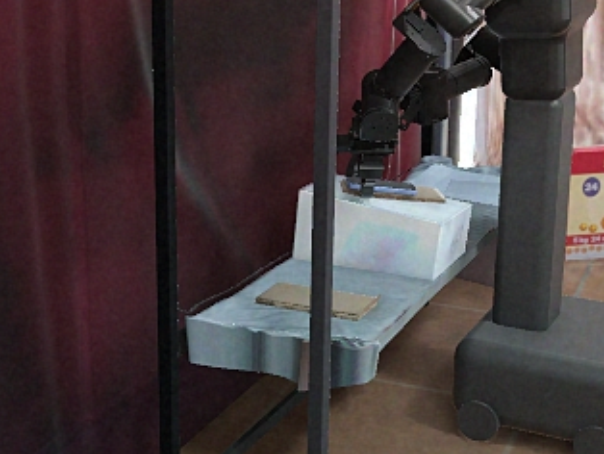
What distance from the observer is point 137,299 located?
2.599 metres

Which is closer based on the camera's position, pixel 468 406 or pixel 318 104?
pixel 318 104

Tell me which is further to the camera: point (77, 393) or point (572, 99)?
point (572, 99)

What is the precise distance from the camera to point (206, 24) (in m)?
2.711

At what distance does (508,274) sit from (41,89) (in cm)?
130.7

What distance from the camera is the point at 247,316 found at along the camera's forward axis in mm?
2497

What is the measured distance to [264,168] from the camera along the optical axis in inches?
123.75

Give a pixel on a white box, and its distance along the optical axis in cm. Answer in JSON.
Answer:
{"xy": [437, 233], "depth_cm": 271.1}

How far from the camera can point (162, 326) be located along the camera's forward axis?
236.3 centimetres

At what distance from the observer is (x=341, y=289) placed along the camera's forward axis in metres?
2.681

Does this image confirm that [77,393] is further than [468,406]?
No

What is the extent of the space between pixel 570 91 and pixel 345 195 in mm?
605

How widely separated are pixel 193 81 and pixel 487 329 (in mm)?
949

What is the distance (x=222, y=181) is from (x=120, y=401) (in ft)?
2.022

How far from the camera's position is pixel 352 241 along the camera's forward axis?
2.798m

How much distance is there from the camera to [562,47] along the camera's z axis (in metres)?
2.768

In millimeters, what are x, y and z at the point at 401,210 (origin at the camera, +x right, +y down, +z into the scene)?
(224, -37, 2762)

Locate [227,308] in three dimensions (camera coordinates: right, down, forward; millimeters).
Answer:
(-154, 169, 2535)
